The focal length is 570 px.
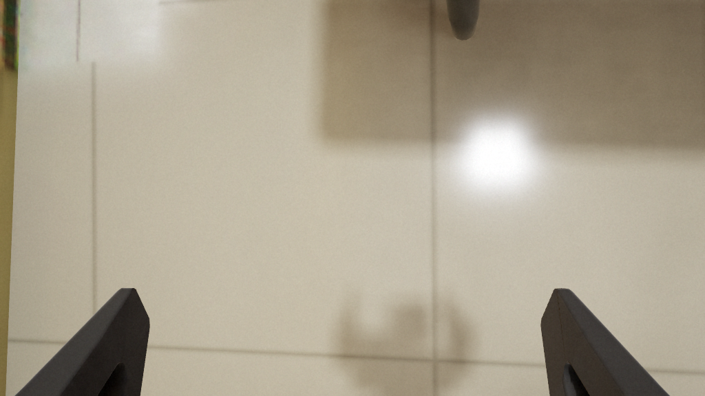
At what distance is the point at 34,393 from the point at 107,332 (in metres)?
0.017

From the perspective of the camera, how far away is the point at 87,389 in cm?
10.0

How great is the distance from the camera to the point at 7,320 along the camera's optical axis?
87.7 centimetres

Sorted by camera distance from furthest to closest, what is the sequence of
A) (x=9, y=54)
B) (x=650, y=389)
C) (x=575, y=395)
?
(x=9, y=54) → (x=575, y=395) → (x=650, y=389)

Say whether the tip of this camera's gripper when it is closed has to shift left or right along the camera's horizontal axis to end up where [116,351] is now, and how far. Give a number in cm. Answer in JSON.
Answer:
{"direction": "left", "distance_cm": 4.5}

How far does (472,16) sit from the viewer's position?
25.48 inches

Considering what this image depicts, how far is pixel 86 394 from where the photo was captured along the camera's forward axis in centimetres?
10.0

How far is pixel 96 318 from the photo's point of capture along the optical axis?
0.359 ft

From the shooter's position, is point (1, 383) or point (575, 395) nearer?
point (575, 395)

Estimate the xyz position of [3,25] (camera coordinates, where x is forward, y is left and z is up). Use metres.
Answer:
(0.845, 0.521, 0.258)

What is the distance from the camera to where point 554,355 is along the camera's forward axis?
121 mm

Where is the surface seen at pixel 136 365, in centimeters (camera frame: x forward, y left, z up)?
(12.1, 4.6, -3.6)

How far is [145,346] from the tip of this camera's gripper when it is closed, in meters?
0.046

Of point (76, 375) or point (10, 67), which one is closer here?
point (76, 375)

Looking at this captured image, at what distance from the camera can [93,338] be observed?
10.4 cm

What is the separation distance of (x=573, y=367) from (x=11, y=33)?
97.9 cm

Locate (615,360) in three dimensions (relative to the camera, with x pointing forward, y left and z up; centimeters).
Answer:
(9.8, -4.6, -2.8)

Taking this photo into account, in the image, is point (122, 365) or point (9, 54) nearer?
point (122, 365)

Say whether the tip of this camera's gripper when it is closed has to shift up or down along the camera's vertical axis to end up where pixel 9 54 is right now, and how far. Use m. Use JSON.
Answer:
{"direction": "up", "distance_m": 0.241}

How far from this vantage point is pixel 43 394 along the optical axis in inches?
3.58

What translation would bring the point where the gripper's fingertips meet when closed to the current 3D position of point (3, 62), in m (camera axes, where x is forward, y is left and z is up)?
(0.724, 0.520, 0.227)

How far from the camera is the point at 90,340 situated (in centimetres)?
10.3

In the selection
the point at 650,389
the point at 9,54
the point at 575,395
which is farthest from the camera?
the point at 9,54

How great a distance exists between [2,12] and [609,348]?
981mm

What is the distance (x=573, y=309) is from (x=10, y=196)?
95.0 cm
